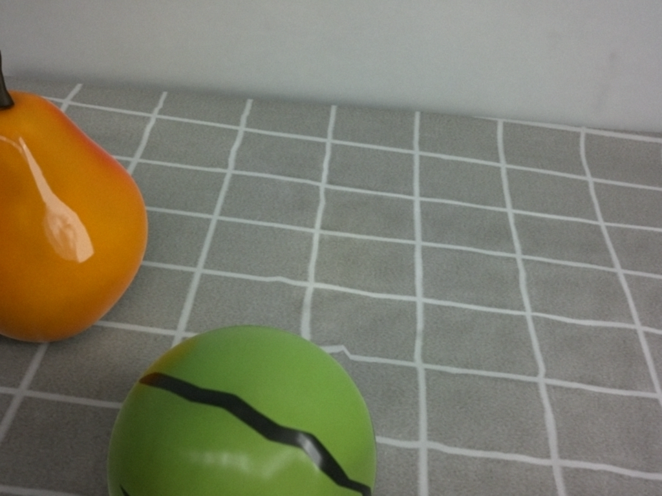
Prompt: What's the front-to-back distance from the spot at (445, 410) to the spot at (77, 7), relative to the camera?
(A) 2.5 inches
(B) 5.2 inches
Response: B

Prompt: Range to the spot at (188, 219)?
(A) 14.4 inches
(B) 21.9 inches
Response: A

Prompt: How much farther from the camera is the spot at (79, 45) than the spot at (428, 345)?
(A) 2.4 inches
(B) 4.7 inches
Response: B

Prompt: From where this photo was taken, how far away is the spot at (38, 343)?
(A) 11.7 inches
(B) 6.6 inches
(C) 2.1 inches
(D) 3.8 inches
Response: A

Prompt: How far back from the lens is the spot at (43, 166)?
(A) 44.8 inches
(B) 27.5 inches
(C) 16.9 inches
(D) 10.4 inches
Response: D

